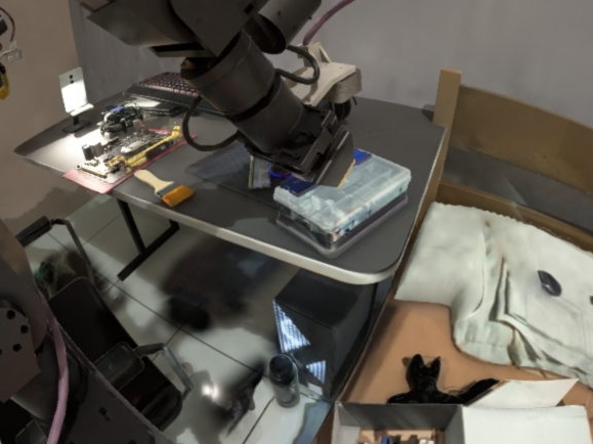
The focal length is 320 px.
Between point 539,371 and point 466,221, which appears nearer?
point 539,371

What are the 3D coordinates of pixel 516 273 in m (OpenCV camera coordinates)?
(0.466, 0.104, 0.572)

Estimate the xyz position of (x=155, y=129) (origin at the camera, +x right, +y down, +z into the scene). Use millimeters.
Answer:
(-333, -220, 696)

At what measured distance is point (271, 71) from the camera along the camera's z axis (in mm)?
233

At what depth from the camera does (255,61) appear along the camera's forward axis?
21.4 centimetres

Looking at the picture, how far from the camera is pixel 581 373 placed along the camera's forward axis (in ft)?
1.396

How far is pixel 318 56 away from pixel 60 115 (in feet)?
6.512

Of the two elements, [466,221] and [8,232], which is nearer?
[8,232]

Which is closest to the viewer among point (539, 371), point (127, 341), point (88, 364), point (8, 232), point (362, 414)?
point (8, 232)

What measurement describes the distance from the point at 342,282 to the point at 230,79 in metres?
0.618

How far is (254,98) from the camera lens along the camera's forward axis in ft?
0.754

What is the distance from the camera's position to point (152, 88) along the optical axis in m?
0.801

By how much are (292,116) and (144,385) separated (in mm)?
580

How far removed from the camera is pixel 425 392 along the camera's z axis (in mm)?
471

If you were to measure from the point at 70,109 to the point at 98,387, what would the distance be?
0.855 meters

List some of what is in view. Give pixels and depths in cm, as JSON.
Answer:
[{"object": "clear plastic case", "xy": [372, 189], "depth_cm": 35.2}, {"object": "white cloth", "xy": [534, 312], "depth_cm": 51.4}, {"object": "motherboard", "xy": [99, 162], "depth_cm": 56.2}]

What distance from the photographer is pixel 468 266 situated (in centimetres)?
61.8

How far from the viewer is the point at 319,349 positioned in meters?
0.736
